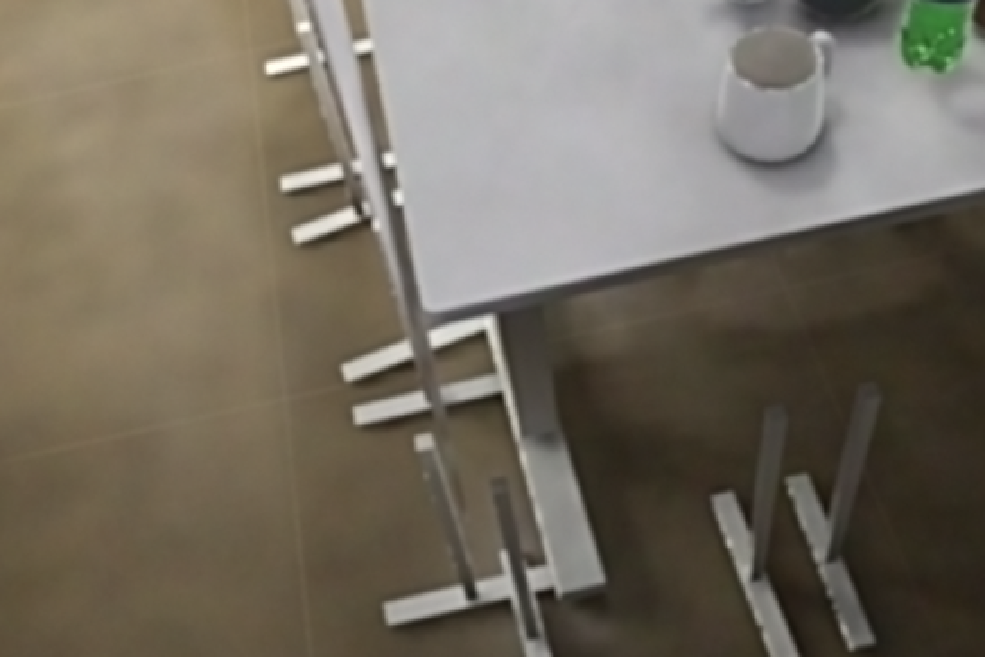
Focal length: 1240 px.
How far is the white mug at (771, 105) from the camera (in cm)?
112.8
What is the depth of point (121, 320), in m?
2.084
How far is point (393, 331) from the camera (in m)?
1.993
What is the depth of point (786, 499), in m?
1.724
